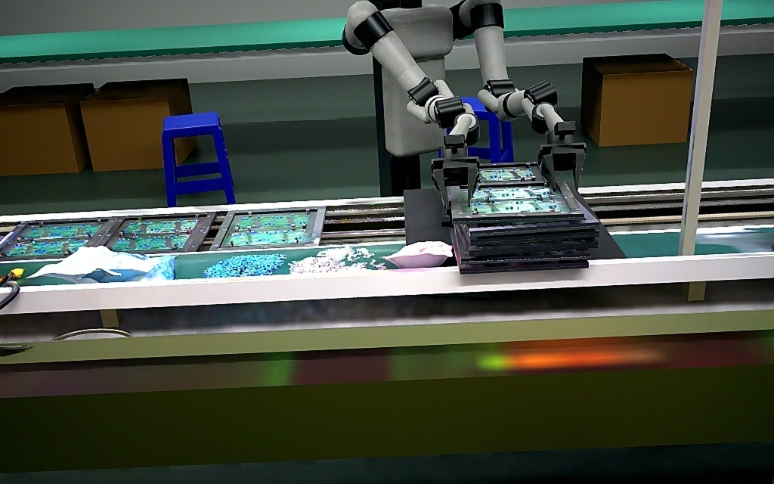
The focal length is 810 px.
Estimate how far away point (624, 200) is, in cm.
213.7
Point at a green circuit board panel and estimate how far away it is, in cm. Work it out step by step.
Position in the image: (163, 225)
Edges: (127, 228), (195, 225)
Apparent size = √((195 - 127)² + (228 - 225)²) = 68 px
True size ≈ 17.8 cm
Depth = focal length × true size / apparent size = 810 × 17.8 / 68 = 212.0 cm
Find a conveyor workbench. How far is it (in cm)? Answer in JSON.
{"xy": [337, 206], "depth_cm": 215.2}
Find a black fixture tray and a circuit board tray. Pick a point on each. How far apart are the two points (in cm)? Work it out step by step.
Black fixture tray: at (199, 231), depth ≈ 203.5 cm
Circuit board tray: at (292, 232), depth ≈ 200.9 cm
Offset across the image ≈ 23.5 cm
Depth offset = 203.5 - 200.9 = 2.6 cm
Total distance = √(offset across the image² + depth offset²) = √(23.5² + 2.6²) = 23.6 cm
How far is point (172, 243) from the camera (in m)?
1.983
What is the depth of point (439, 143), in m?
2.373
